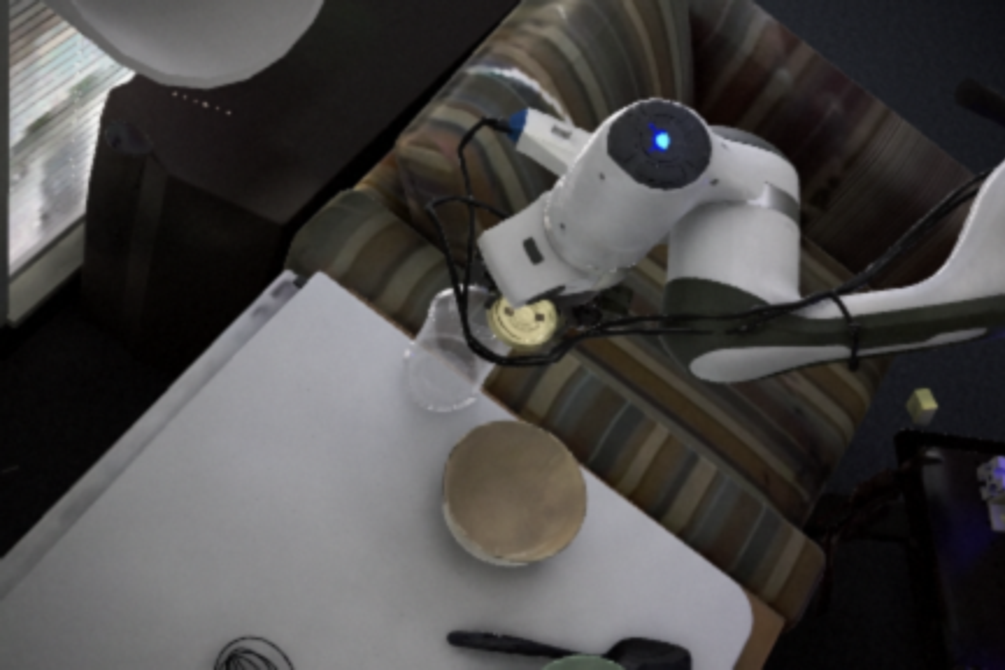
Determine whether the beige bowl at column 492, row 480 is narrower than 0.06 m. Write 1 for yes and 0 for no.
0

Need depth of the beige bowl at column 492, row 480 from the camera. Tell me briefly.
The beige bowl at column 492, row 480 lies at roughly 1.34 m from the camera.

